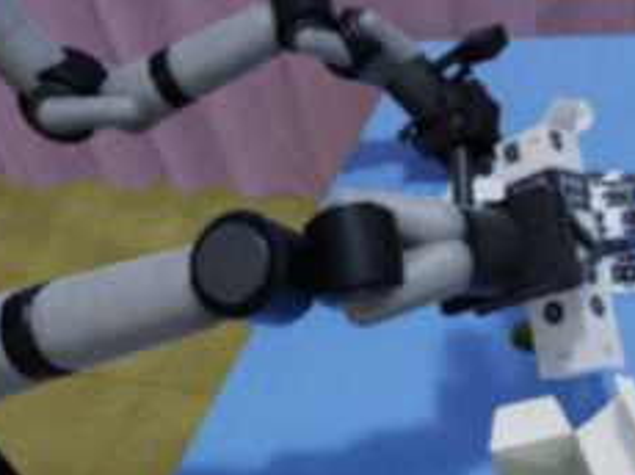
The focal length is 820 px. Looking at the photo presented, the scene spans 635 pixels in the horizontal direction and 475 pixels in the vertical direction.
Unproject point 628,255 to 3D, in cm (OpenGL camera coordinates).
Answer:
(28.8, -1.7, -74.6)

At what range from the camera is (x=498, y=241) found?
50.5 centimetres

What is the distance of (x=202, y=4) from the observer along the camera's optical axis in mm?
2050

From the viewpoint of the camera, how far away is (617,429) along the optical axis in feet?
1.26

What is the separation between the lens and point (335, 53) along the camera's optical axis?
84.4 cm

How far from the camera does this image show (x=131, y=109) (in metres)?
0.89

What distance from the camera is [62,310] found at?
51.6 cm

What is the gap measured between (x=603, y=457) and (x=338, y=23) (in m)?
0.58

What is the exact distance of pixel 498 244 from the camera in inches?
19.85

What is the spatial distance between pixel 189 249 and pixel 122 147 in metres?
2.04

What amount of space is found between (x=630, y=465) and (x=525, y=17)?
1.64 m

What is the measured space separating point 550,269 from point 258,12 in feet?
1.55

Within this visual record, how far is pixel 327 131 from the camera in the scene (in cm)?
217.8

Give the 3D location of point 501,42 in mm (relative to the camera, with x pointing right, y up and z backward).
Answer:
(183, 191, -821)

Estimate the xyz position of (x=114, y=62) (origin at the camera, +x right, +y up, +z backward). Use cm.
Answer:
(-55.1, 47.4, -232.3)

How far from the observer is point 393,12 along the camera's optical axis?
189.3 cm
